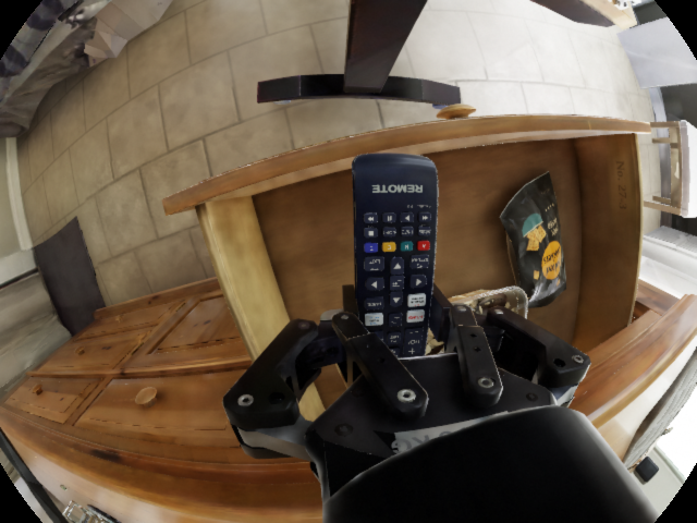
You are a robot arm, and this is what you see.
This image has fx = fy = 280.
In the camera on the hand, the black bag at [534, 244] is how much up or down from the gripper center line?
Answer: Up: 5 millimetres
Along the line the hand is pointing, how far ahead of the fingertips does the clear plastic tub at [518, 300] lie?
Answer: About 102 millimetres
How do I reposition the tool tip sideways and up or down so it's aimed at the clear plastic tub at [518, 300]?
Answer: Right: 191 millimetres / down: 63 millimetres
